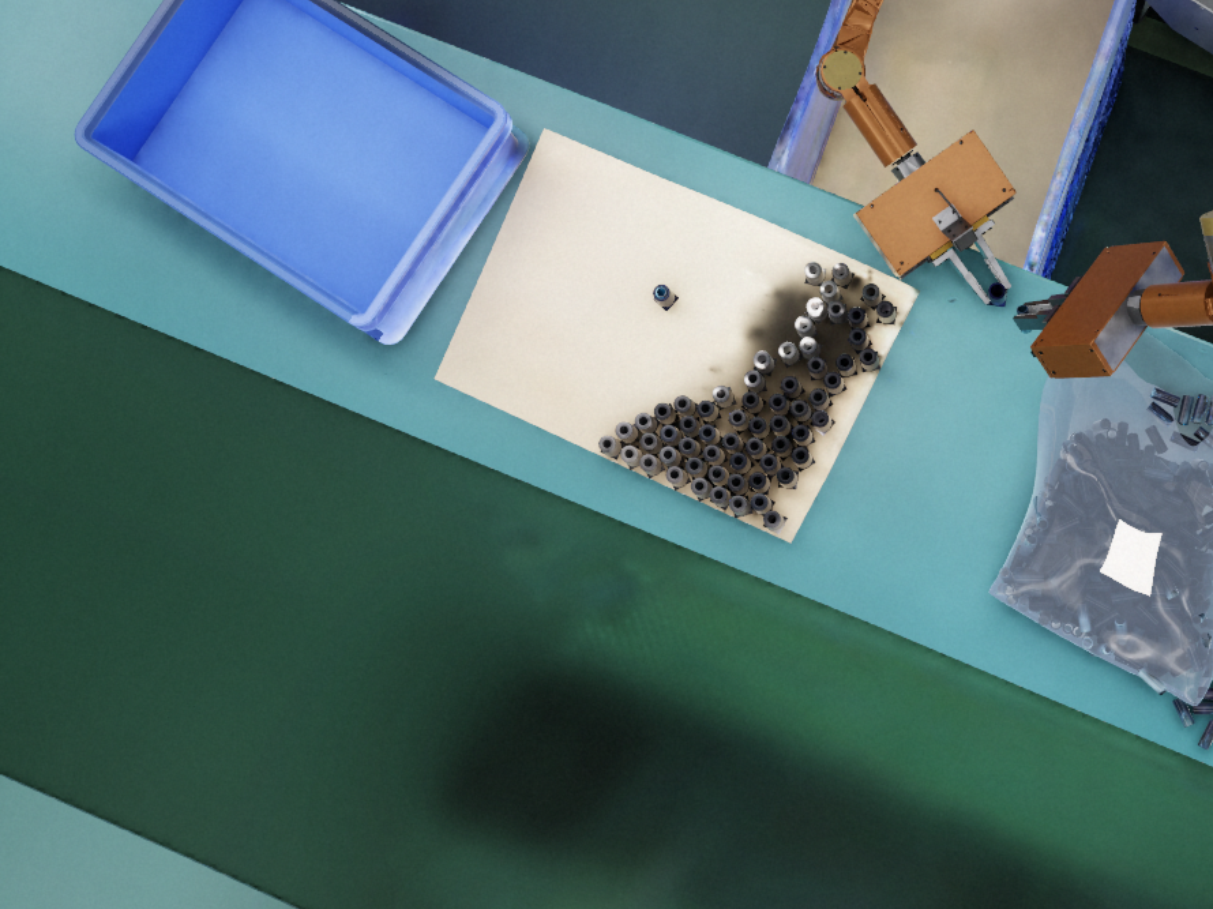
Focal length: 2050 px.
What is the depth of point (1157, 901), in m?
2.17
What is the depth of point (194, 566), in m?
2.28
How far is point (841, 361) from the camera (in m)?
2.22
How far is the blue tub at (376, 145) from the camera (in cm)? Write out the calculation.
True size ≈ 41.4 cm
Edge pixels: (143, 29), (467, 241)
Apparent size = √((467 - 143)² + (241 - 29)²) = 387 px
Distance from the camera = focal length · true size / apparent size = 2050 · 41.4 / 387 = 219.3 cm
